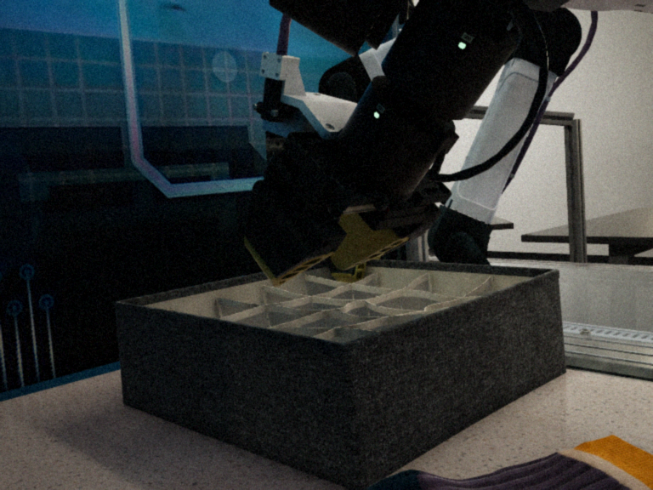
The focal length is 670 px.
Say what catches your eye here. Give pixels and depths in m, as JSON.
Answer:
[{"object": "grey fabric organizer box", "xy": [326, 346], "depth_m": 0.447}]

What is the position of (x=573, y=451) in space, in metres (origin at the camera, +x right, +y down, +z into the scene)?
(0.168, 0.141, 0.458)

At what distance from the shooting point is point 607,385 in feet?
2.04

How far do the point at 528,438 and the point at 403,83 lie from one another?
30.8 cm

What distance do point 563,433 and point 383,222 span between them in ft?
0.83

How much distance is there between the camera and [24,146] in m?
0.78

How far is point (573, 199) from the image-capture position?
158.1 cm

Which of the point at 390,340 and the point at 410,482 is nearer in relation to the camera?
the point at 410,482

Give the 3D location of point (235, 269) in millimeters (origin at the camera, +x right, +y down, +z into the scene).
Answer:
(-134, 36, 989)

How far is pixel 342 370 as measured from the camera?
44.1cm

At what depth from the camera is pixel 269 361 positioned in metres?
0.50

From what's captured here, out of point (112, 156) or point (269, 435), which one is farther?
point (112, 156)

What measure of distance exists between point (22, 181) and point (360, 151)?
0.54m

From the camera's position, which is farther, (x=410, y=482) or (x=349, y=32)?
(x=410, y=482)

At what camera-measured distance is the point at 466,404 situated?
0.55m

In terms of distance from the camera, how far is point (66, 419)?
641mm

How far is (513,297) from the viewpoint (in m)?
0.59

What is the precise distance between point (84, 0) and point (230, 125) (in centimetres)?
25.4
